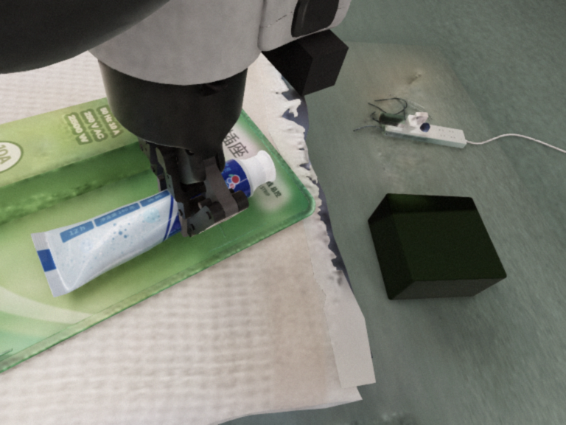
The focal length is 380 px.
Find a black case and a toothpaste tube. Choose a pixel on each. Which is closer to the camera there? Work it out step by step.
Black case: pixel (452, 242), depth ~ 109.0 cm
Toothpaste tube: pixel (62, 268), depth ~ 27.2 cm
Compare the depths: 27.2 < 109.0
Answer: toothpaste tube
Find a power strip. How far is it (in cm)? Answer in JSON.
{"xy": [424, 134], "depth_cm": 151.7}
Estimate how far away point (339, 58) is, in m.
0.20
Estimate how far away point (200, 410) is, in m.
0.26
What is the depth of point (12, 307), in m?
0.27
